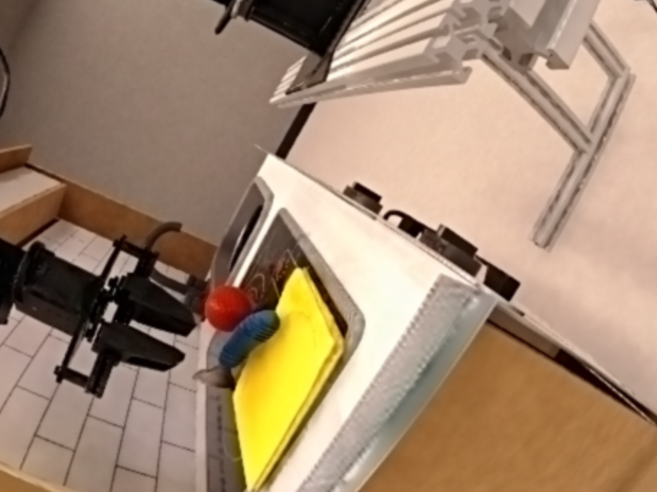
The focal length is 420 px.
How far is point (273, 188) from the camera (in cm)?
53.6
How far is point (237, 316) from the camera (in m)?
0.345
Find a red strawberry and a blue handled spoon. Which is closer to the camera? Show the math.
Red strawberry: pixel (228, 312), depth ~ 34.4 cm
Blue handled spoon: pixel (249, 339), depth ~ 27.8 cm
Comparison: 27.8 < 34.4
Answer: blue handled spoon
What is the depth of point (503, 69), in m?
0.570
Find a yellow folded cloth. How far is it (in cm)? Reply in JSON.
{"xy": [306, 336], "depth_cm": 22.8}
